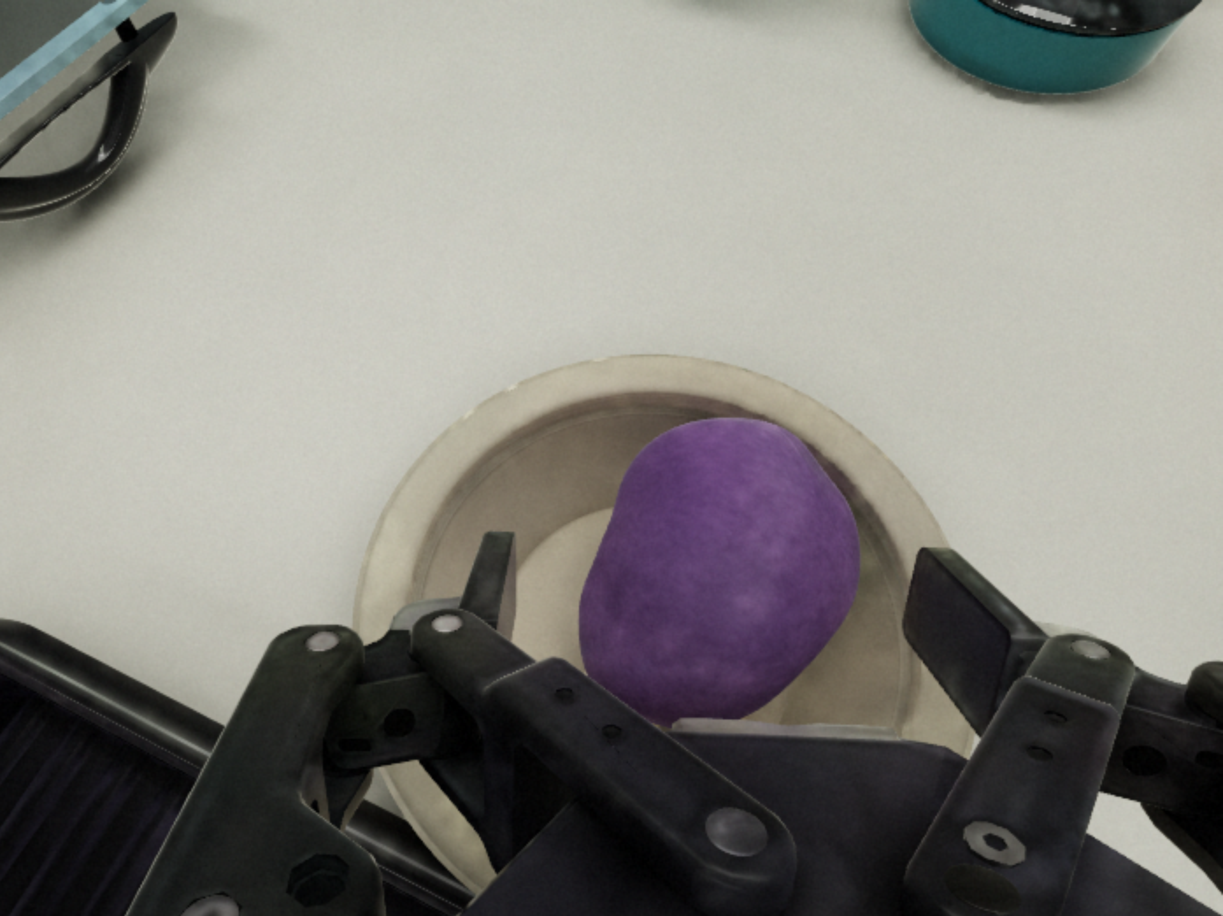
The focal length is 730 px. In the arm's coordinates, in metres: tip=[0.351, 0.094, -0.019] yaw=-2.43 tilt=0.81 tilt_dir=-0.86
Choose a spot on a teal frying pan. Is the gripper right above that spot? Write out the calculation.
Teal frying pan: at (1099, 62)
Spot straight below the gripper: (669, 618)
Offset right in the picture: about 0.180 m
Offset up in the picture: about 0.236 m
Picture right, in the arm's axes = (cos(yaw), sin(yaw)) = (cos(-2.43), sin(-2.43)) = (-0.757, -0.653)
Picture up, in the arm's axes = (-sin(yaw), cos(yaw)) = (0.653, -0.757)
Move = offset right * picture right + offset up * picture up = 0.180 * (-0.757, -0.653) + 0.236 * (0.653, -0.757) = (0.018, -0.296) m
Target = tip + move = (0.351, 0.094) + (0.018, -0.296) = (0.369, -0.202) m
Length of the move = sqrt(0.018^2 + (-0.296)^2) = 0.297 m
Lined up (within 0.02 m)? 0.297 >= 0.02, so no
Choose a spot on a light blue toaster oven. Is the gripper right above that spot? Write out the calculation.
Light blue toaster oven: at (13, 53)
Spot straight below the gripper: (669, 618)
Offset right in the picture: about -0.243 m
Offset up in the picture: about 0.194 m
Picture right, in the arm's axes = (cos(yaw), sin(yaw)) = (cos(-2.43), sin(-2.43)) = (-0.757, -0.653)
Picture up, in the arm's axes = (-sin(yaw), cos(yaw)) = (0.653, -0.757)
Move = offset right * picture right + offset up * picture up = -0.243 * (-0.757, -0.653) + 0.194 * (0.653, -0.757) = (0.311, 0.012) m
Target = tip + move = (0.351, 0.094) + (0.311, 0.012) = (0.662, 0.106) m
Length of the move = sqrt(0.311^2 + 0.012^2) = 0.311 m
Lined up (within 0.02 m)? 0.311 >= 0.02, so no
